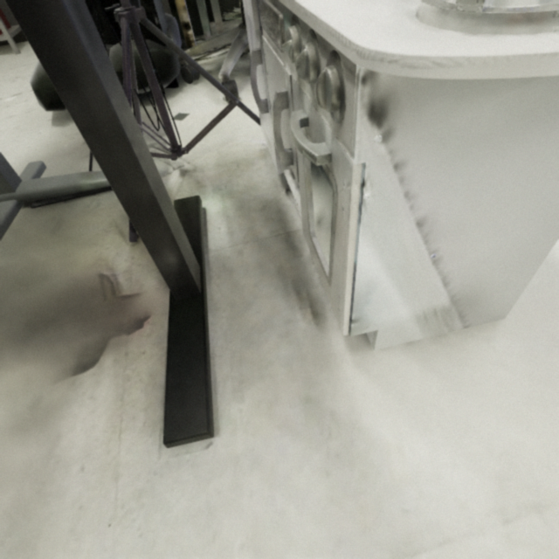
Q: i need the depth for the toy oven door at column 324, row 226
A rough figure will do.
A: About 52 cm.
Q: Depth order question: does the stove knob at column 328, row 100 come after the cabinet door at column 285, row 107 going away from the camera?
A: No.
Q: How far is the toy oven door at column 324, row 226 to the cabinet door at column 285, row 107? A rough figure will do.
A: About 20 cm.
